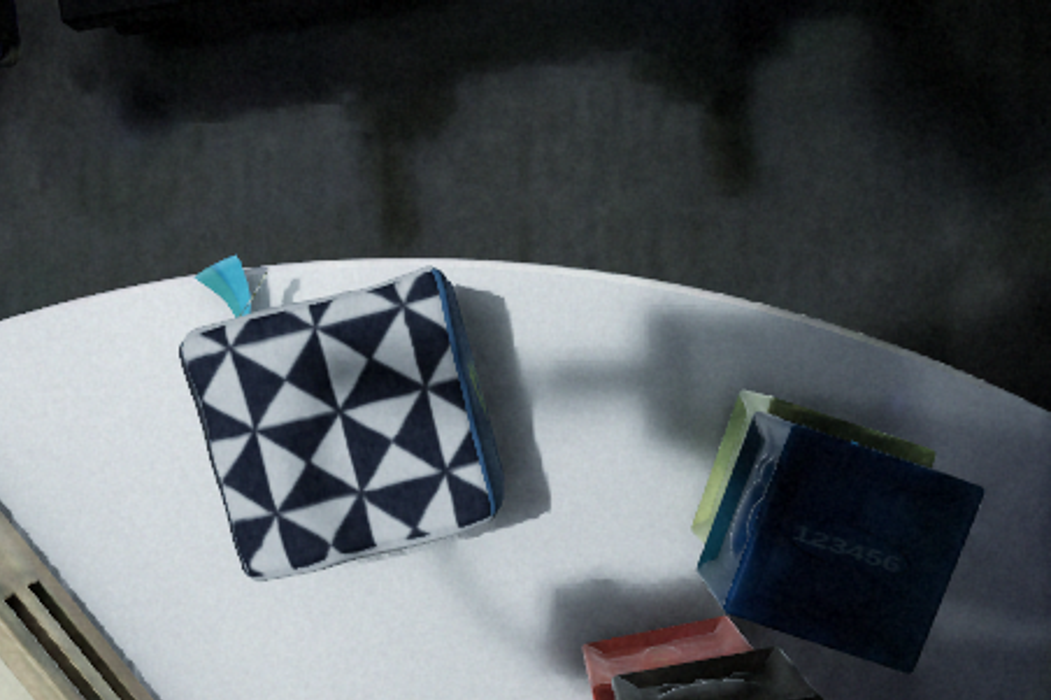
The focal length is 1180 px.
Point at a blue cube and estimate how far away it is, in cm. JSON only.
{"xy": [863, 550], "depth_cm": 31.5}
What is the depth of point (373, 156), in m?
1.146
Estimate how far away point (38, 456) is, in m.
0.431
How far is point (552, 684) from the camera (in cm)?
43.0
